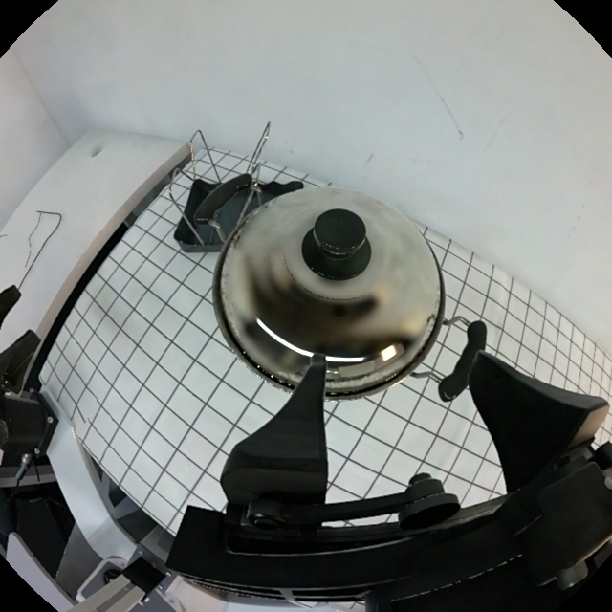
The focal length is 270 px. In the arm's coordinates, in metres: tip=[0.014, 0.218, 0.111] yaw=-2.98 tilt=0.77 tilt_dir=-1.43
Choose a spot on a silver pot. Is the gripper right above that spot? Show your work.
Silver pot: pixel (461, 370)
Where the gripper would land: (363, 386)
Gap right in the image ≈ 0.079 m
Gap up in the image ≈ 0.007 m
Image right, in the arm's axes = (cos(yaw), sin(yaw)) = (cos(-2.98), sin(-2.98)) = (-0.987, -0.161)
Image up, in the arm's axes = (-sin(yaw), cos(yaw)) = (0.161, -0.987)
Move = gap right × image right + gap up × image up = 0.079 × (-0.987, -0.161) + 0.007 × (0.161, -0.987) = (-0.077, -0.020) m
Goal = tip + move = (0.014, 0.218) + (-0.077, -0.020) = (-0.063, 0.198) m
Distance to move = √((-0.077)² + (-0.020)²) = 0.080 m
Lined up (within 0.02 m)? 0.080 ≥ 0.02, so no
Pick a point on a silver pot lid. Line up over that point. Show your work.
Silver pot lid: pixel (280, 279)
Where the gripper would land: (363, 386)
Gap right in the image ≈ -0.067 m
Gap up in the image ≈ 0.074 m
Image right, in the arm's axes = (cos(yaw), sin(yaw)) = (cos(-2.98), sin(-2.98)) = (-0.987, -0.161)
Image up, in the arm's axes = (-sin(yaw), cos(yaw)) = (0.161, -0.987)
Move = gap right × image right + gap up × image up = -0.067 × (-0.987, -0.161) + 0.074 × (0.161, -0.987) = (0.078, -0.062) m
Goal = tip + move = (0.014, 0.218) + (0.078, -0.062) = (0.092, 0.156) m
Distance to move = √(0.078² + (-0.062)²) = 0.100 m
Lined up already (within 0.02 m)? 0.100 ≥ 0.02, so no
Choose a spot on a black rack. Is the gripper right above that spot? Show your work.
Black rack: pixel (191, 233)
Where the gripper would land: (363, 386)
Gap right in the image ≈ -0.245 m
Gap up in the image ≈ 0.243 m
Image right, in the arm's axes = (cos(yaw), sin(yaw)) = (cos(-2.98), sin(-2.98)) = (-0.987, -0.161)
Image up, in the arm's axes = (-sin(yaw), cos(yaw)) = (0.161, -0.987)
Move = gap right × image right + gap up × image up = -0.245 × (-0.987, -0.161) + 0.243 × (0.161, -0.987) = (0.281, -0.200) m
Goal = tip + move = (0.014, 0.218) + (0.281, -0.200) = (0.295, 0.018) m
Distance to move = √(0.281² + (-0.200)²) = 0.345 m
Lined up (within 0.02 m)? 0.345 ≥ 0.02, so no
